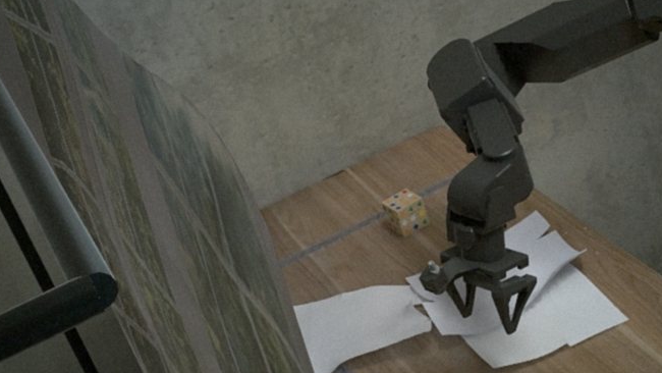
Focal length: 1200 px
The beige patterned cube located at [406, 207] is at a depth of 2.07 meters.
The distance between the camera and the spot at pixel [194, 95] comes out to 2.22 meters.
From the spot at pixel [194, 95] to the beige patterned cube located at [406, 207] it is 0.46 meters.
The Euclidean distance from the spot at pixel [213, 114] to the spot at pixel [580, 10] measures 0.85 meters.
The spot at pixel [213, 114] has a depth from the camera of 2.24 meters.
